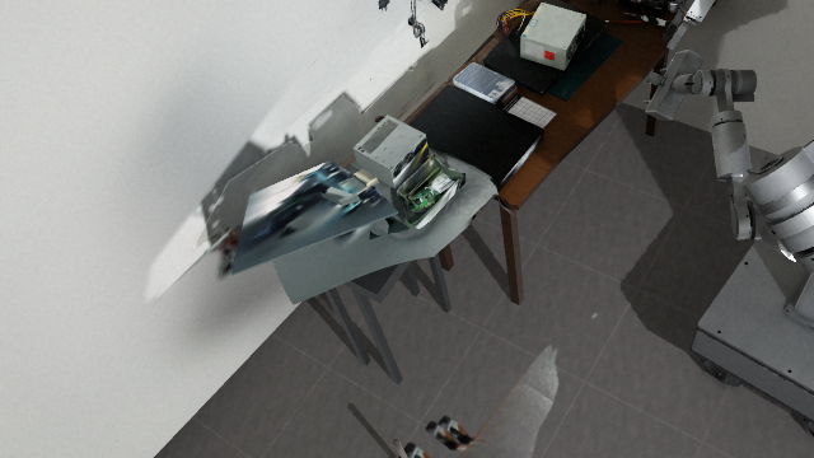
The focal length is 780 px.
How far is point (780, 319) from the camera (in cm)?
217.6
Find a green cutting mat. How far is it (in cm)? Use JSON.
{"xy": [583, 64], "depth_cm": 240.5}
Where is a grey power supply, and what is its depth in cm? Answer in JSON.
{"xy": [391, 143], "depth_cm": 209.1}
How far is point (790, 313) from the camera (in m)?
2.169
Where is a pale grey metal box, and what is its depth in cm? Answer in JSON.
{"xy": [552, 27], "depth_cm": 235.1}
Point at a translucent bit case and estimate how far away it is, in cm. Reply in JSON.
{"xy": [478, 85], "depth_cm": 235.9}
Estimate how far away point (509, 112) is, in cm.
234.5
